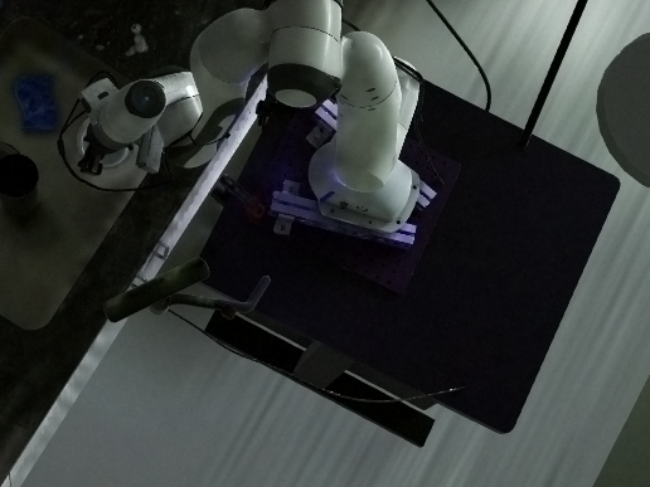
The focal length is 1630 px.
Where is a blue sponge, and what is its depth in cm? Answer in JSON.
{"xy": [27, 91], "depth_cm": 326.8}
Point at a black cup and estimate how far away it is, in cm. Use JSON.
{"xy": [17, 173], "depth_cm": 310.3}
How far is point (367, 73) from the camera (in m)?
2.633
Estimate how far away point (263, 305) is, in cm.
319.3
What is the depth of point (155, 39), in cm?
320.3
